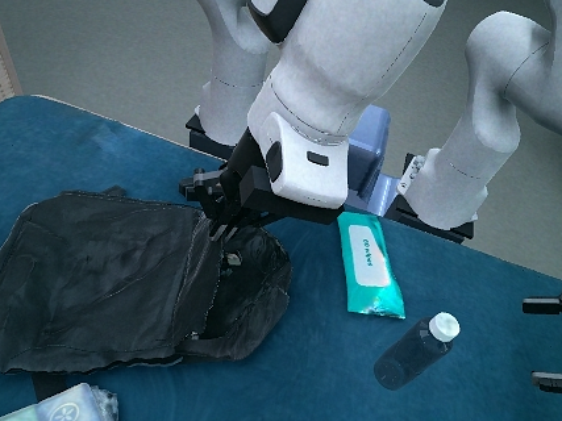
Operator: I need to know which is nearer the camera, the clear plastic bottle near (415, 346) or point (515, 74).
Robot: The clear plastic bottle near (415, 346).
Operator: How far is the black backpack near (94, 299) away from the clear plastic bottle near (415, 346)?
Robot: 0.446 meters.
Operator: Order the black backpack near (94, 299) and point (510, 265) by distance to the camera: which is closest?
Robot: The black backpack near (94, 299).
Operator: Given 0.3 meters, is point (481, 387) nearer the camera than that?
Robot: No.
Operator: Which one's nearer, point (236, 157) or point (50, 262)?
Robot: Point (236, 157).
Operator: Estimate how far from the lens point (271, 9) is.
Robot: 0.314 meters.
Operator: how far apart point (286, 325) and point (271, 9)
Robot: 0.475 meters.
